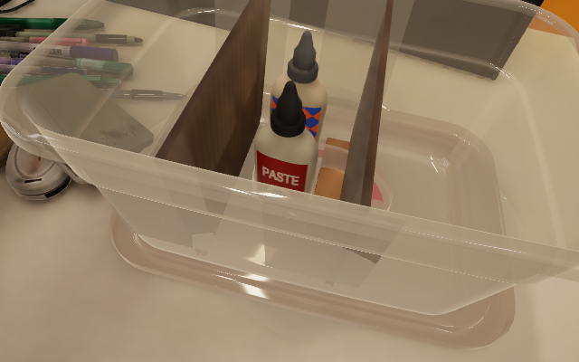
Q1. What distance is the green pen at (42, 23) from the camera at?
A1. Maybe 15.9 inches.

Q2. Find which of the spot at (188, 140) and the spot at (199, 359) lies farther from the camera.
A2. The spot at (199, 359) sits farther back.

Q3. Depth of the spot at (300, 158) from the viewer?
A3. 9.2 inches from the camera.

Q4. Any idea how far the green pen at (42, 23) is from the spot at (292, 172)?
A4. It's about 13.6 inches.

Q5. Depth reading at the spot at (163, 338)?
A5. Close to 9.1 inches.

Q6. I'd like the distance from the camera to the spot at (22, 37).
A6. About 15.2 inches from the camera.

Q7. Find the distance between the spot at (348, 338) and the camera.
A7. That's 9.4 inches.

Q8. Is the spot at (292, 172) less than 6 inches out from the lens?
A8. no

